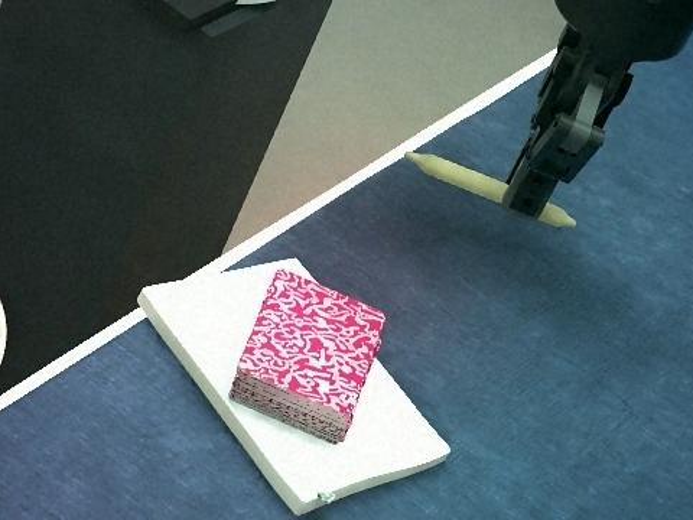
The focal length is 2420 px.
What depth would a depth sensor at the camera report for the spot at (x=126, y=497)? Answer in a sentence.
Its depth is about 1.09 metres.
How much distance separates the camera from the spot at (x=672, y=475)? Answer in a sentence.
I'd estimate 1.24 metres.
How far into the scene is the pale yellow-green stick at (x=436, y=165), counting from the camera? Answer in a sentence.
The depth is 1.31 metres.
distance camera the spot at (x=234, y=363)
Tell me briefly.
About 1.17 metres from the camera.
